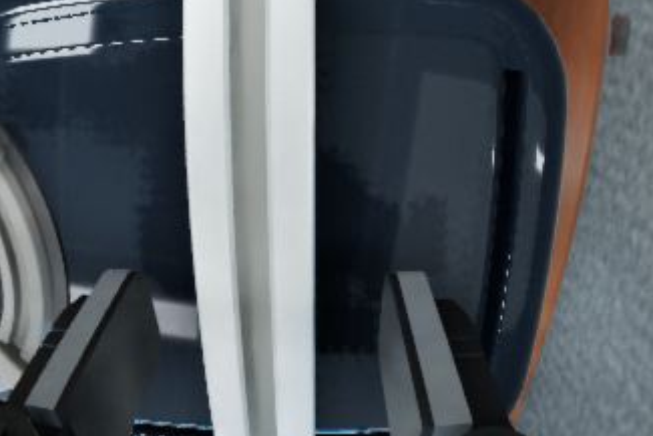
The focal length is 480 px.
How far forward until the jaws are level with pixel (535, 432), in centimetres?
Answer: 4.3 cm.
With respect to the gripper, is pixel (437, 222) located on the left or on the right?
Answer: right
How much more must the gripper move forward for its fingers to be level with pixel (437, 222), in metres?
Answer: 0.020 m from the fingertips.
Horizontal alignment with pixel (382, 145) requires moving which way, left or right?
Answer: Right, as far as I can tell.
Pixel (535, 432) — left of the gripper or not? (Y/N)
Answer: N
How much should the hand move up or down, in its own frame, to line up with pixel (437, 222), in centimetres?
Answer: In gripper coordinates, the vertical correction needed to align with pixel (437, 222) is 1.1 cm up.
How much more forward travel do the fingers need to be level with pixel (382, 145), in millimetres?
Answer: Around 24 mm to go.
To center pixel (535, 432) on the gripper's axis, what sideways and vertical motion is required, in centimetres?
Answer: You'd move 10.2 cm to the right and 10.4 cm down.
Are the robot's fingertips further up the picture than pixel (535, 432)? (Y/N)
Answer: Y.
